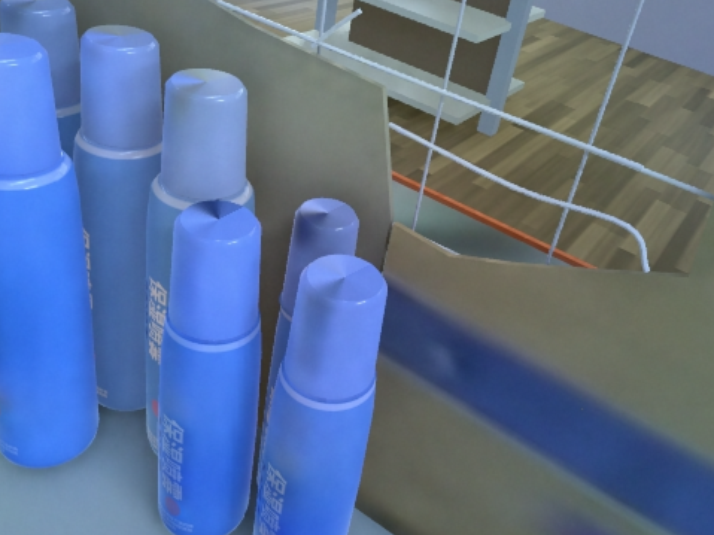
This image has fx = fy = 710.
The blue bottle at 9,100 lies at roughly 10.9 inches from the camera.
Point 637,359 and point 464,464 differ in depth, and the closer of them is point 637,359.
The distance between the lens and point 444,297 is 12.1 inches.
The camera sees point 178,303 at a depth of 11.4 inches.
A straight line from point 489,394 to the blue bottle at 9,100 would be 9.0 inches long.
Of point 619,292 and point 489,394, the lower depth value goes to point 619,292.
